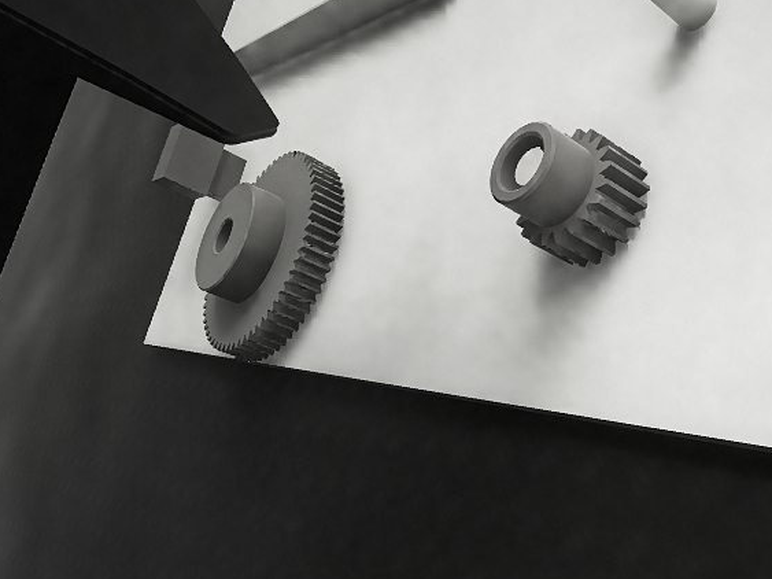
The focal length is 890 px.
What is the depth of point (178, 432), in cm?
30.1
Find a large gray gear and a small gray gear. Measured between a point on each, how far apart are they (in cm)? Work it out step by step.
Large gray gear: pixel (258, 253), depth ≈ 24.3 cm
Small gray gear: pixel (565, 201), depth ≈ 15.0 cm
Offset in the image plane ≈ 7.2 cm
Depth offset = 24.3 − 15.0 = 9.3 cm
Total distance = √(offset in the image plane² + depth offset²) = √(7.2² + 9.3²) = 11.8 cm
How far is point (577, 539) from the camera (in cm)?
14.9
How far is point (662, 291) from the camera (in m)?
0.14
